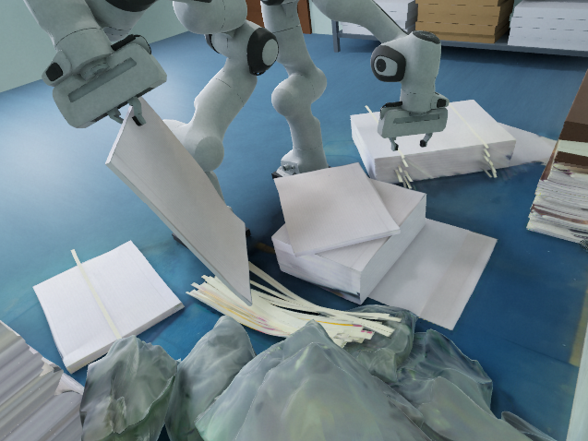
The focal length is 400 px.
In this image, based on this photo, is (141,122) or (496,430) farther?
(141,122)

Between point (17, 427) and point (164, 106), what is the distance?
207.4 centimetres

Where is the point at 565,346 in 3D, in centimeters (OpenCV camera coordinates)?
(64.1, 29.8, 84.6)

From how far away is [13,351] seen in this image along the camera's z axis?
64.2 centimetres

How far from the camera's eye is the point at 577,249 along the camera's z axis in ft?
3.538

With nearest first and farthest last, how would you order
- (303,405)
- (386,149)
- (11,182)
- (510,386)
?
(303,405) < (510,386) < (386,149) < (11,182)

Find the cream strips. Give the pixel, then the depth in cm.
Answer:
(287, 328), 97.9 cm

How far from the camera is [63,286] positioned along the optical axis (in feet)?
4.198

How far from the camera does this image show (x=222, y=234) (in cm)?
92.7

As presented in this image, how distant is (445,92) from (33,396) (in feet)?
7.089

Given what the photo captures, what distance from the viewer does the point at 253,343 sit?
101.0 cm

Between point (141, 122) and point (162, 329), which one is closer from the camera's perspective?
point (141, 122)

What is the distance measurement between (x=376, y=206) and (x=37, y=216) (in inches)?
51.92

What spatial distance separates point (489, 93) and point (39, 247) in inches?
84.74

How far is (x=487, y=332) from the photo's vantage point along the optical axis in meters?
0.913

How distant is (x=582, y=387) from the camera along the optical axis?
70.5 centimetres

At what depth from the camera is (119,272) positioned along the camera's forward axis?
129.4 cm

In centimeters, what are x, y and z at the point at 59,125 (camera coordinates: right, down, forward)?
(-128.5, -52.3, 244.3)
